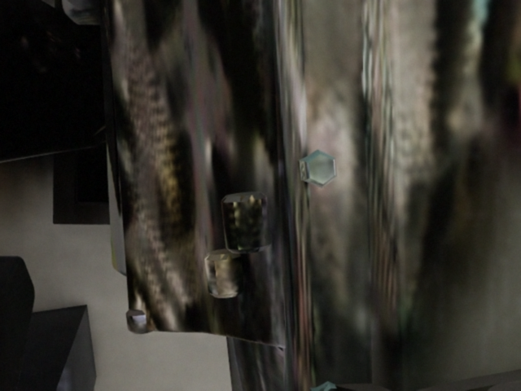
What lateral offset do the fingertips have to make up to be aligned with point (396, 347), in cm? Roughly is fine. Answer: Right 4 cm
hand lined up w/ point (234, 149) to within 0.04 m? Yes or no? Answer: No
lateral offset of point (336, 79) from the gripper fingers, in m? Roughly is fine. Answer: Right 0.02 m
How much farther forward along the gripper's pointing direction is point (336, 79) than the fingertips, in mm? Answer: 105 mm
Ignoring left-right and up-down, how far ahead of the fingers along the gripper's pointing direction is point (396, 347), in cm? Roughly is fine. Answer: 5 cm
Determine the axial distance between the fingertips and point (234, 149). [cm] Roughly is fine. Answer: 13 cm
